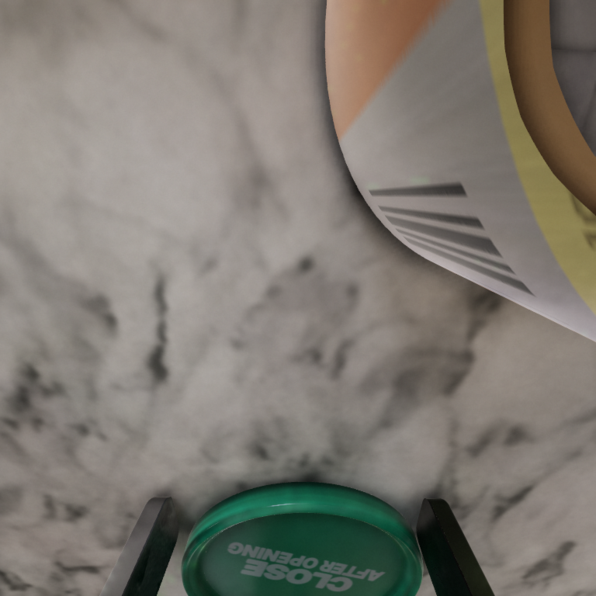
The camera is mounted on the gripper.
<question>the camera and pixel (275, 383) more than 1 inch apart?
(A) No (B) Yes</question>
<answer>(B)</answer>
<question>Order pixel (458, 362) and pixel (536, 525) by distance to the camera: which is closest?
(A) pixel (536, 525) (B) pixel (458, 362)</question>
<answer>(B)</answer>
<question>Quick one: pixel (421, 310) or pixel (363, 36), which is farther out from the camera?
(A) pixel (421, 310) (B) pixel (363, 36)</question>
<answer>(A)</answer>
